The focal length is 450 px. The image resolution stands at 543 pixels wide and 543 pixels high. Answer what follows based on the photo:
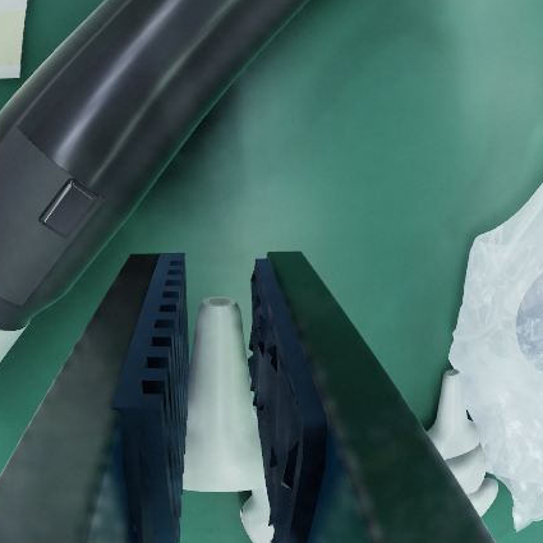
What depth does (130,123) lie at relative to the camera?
0.272 feet

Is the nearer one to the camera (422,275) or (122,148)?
(122,148)

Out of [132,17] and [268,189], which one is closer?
[132,17]

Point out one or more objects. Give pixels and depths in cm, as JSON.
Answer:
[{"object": "black electric screwdriver", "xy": [159, 32], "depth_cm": 7.8}]

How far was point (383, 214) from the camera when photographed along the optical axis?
0.136m

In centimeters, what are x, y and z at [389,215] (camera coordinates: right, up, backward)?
(3.7, 1.7, -13.7)

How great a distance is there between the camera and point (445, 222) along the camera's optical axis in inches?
5.52

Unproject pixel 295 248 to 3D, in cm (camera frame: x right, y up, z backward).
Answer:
(0.7, 0.7, -13.6)

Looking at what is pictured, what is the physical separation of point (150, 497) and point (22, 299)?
7.0 cm

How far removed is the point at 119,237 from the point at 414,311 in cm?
9.8

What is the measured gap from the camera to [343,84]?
0.404 feet

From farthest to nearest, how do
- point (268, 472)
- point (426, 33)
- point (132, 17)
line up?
point (426, 33) > point (132, 17) > point (268, 472)

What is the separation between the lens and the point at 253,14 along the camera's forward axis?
0.279ft

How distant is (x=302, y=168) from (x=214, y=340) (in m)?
0.075

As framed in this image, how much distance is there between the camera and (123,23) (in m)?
0.077

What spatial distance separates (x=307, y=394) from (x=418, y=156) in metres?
0.113

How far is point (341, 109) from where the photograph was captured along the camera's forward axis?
12.5 centimetres

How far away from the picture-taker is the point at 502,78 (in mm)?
129
